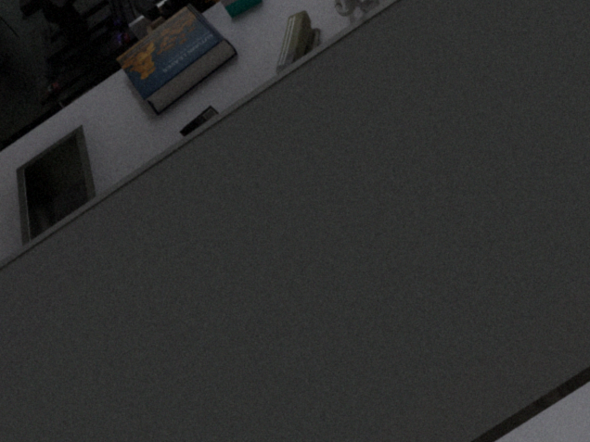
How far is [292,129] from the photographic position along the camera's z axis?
166.6 centimetres

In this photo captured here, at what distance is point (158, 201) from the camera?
1.674m

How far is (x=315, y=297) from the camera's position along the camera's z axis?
1870mm

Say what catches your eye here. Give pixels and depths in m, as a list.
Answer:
- hardcover book [185,40]: 2.026 m

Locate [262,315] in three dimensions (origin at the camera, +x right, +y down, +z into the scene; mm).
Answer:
(-57, 168, 1860)

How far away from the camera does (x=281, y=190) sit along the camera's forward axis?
1725mm

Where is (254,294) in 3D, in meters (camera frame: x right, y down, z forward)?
(-0.071, 0.128, 1.829)

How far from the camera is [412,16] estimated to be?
1.611 meters

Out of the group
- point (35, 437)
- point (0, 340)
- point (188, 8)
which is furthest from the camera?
point (188, 8)

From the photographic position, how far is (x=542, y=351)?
2103 millimetres

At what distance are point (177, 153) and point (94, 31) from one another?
1.113 meters

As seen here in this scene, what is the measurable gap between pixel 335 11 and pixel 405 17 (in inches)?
11.98

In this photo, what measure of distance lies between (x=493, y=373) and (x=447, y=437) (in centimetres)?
17.8

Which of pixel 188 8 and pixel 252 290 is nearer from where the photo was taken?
pixel 252 290

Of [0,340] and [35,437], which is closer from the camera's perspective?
[0,340]

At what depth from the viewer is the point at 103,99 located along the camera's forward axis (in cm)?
213.9

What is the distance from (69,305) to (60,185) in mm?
477

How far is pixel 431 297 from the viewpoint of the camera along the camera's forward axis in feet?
6.378
